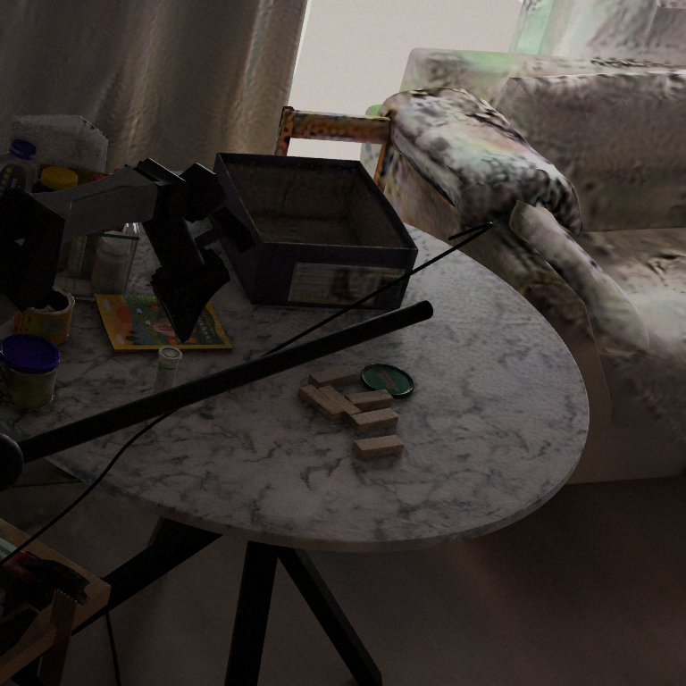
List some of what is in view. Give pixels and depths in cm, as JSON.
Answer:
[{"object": "green round lid", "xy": [370, 373], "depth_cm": 290.2}, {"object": "white panel", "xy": [88, 142], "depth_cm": 289.6}, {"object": "green can", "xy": [31, 396], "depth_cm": 260.2}]

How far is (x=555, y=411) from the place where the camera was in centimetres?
294.4

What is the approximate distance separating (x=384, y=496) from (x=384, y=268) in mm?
523

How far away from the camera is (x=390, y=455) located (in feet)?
8.960

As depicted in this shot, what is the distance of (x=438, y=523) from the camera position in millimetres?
2615

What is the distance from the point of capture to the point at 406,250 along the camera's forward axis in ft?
9.959

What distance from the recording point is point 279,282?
2.994 meters

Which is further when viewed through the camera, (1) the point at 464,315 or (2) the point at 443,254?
(1) the point at 464,315

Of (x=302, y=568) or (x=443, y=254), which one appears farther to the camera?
(x=302, y=568)

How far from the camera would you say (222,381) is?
188.2 centimetres

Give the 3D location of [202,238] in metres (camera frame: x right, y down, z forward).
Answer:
(-0.197, -0.147, 2.606)

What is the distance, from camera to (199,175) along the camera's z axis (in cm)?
256.5

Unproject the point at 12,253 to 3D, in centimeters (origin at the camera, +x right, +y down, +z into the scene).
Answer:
(-41.7, -11.3, 234.0)

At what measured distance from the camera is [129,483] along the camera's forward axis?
252.8cm

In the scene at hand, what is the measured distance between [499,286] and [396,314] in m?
1.215

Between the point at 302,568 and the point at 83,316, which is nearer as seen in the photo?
the point at 83,316

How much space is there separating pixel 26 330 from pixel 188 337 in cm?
26.1

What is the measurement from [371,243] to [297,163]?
0.630 feet
